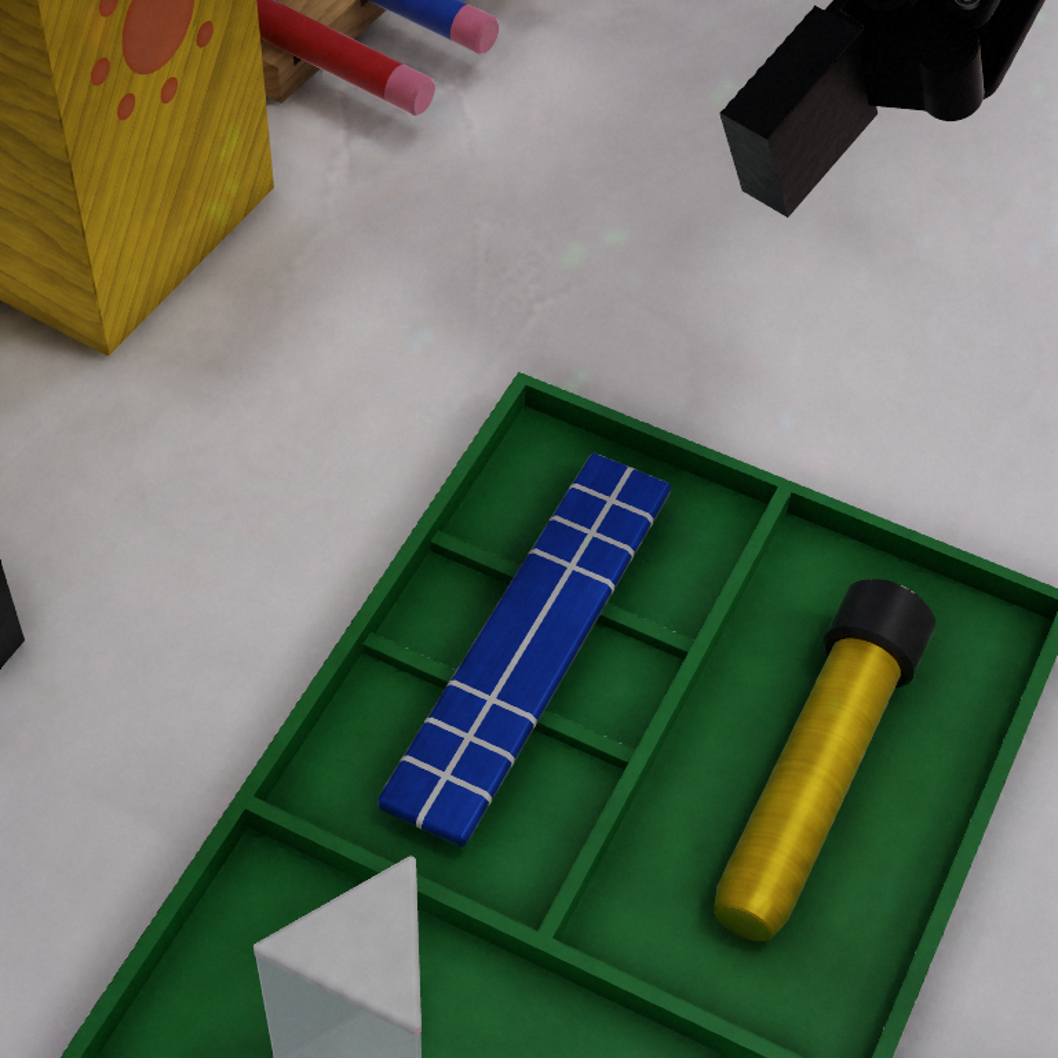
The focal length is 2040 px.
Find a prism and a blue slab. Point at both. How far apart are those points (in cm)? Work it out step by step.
Prism: pixel (323, 969), depth ≈ 26.6 cm
Blue slab: pixel (442, 794), depth ≈ 32.2 cm
Gap in the image plane ≈ 2.0 cm
Depth gap = 32.2 − 26.6 = 5.6 cm
Straight-line distance = √(gap in the image plane² + depth gap²) = √(2.0² + 5.6²) = 5.9 cm
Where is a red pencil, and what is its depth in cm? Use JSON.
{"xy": [379, 84], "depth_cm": 41.2}
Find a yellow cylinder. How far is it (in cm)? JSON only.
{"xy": [787, 830], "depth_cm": 31.4}
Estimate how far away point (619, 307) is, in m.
0.398
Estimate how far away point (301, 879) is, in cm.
32.0
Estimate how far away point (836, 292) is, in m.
0.402
